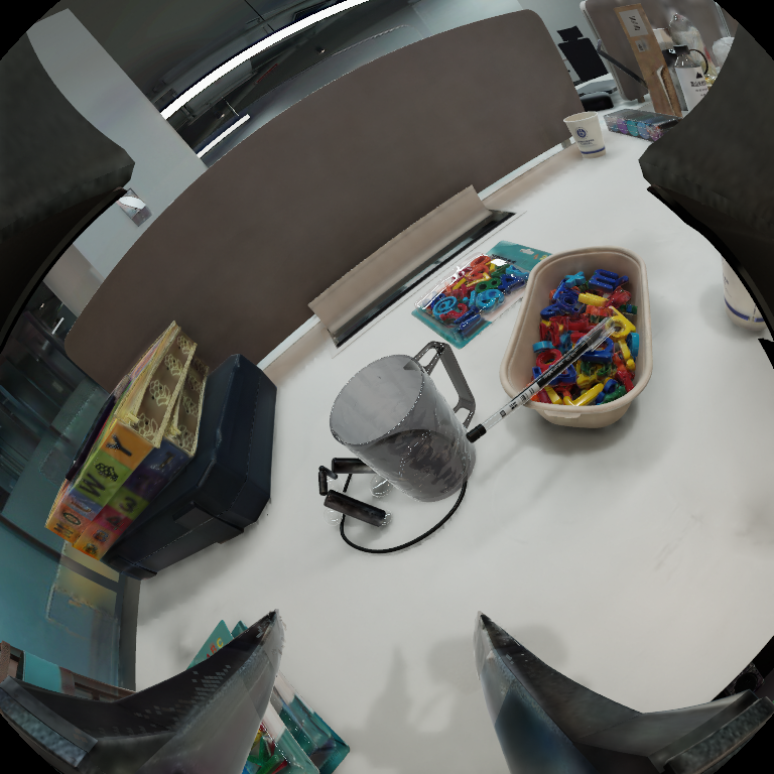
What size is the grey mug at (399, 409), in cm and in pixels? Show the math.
Physical size: about 11.7 cm
Edges: (377, 360), (441, 499)
Size in the image = sqrt((441 - 377)^2 + (499 - 360)^2) = 153 px
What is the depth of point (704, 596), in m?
0.112
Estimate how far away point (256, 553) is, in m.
0.336
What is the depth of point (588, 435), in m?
0.225
